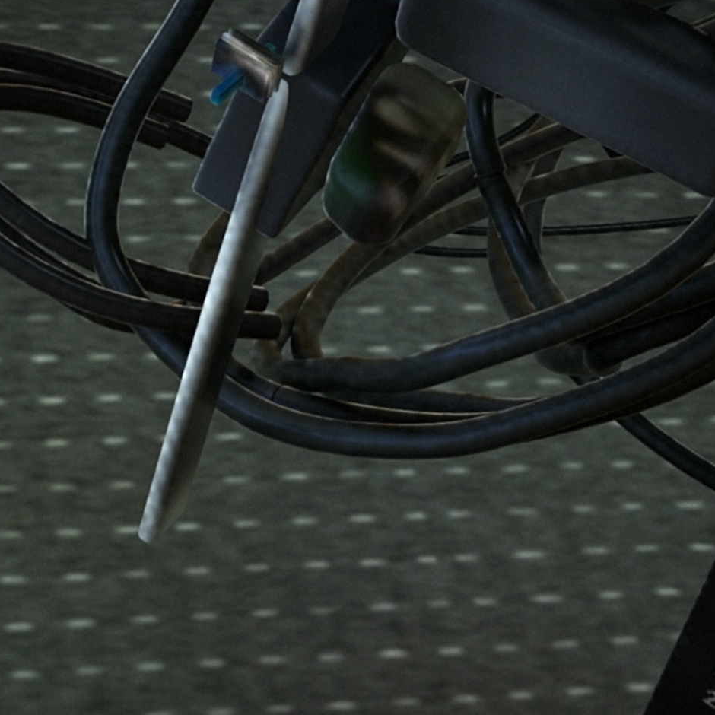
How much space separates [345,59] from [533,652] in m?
0.780

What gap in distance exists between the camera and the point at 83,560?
125.8 cm

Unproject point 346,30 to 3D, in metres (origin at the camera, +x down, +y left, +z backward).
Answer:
(-0.061, 0.002, -0.523)

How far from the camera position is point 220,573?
1268 millimetres

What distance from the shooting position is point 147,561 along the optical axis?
126.5 centimetres

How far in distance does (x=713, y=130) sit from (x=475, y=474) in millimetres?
876

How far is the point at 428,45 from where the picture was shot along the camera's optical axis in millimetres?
481

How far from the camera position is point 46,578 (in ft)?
4.096

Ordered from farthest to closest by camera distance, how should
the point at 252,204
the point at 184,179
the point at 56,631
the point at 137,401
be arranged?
the point at 184,179 → the point at 137,401 → the point at 56,631 → the point at 252,204

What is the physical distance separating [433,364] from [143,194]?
0.839 metres

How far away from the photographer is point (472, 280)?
1.415m

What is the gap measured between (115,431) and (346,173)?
2.707 ft

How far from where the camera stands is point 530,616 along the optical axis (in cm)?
128.4

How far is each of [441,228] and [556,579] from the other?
451 mm

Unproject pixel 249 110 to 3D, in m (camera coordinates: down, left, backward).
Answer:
(-0.046, 0.020, -0.529)

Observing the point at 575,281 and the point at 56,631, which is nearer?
the point at 56,631

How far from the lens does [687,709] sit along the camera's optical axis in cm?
71.6

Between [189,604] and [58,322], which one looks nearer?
[189,604]

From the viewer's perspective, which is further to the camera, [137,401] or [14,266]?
[137,401]

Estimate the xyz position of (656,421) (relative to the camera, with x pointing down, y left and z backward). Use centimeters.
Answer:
(3.1, -14.5, -137.6)

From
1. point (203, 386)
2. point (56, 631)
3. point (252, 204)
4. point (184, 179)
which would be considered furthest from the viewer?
point (184, 179)

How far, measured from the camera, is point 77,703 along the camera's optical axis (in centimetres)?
120.9

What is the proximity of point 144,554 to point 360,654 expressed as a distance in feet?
0.352
